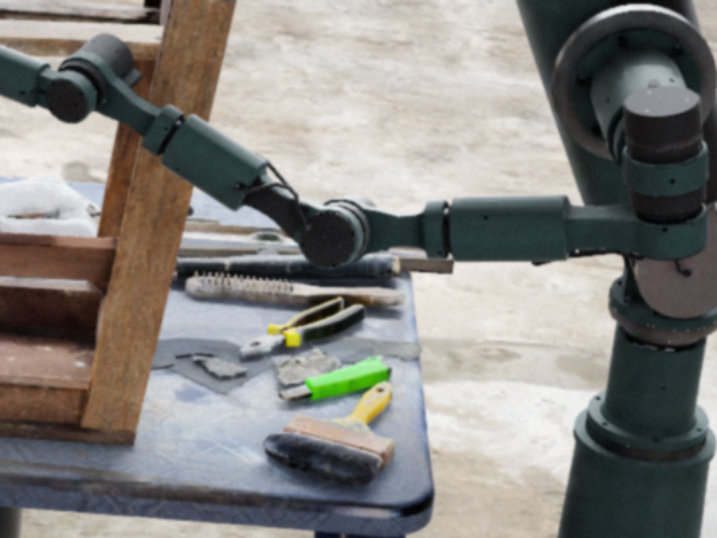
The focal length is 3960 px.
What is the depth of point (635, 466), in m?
4.344
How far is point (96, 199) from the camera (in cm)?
483.1
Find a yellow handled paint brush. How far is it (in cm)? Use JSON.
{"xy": [322, 458], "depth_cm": 422.7}
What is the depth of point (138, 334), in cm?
418.6
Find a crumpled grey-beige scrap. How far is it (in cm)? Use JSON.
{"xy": [296, 368], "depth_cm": 445.5}
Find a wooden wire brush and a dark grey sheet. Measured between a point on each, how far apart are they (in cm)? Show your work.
Wooden wire brush: pixel (216, 285), depth ≈ 461.1 cm
Dark grey sheet: pixel (164, 352), depth ≈ 447.3 cm
Gap across the image ≈ 10.0 cm
Depth gap = 461.1 − 447.3 = 13.8 cm
Total distance = √(gap across the image² + depth gap²) = √(10.0² + 13.8²) = 17.0 cm
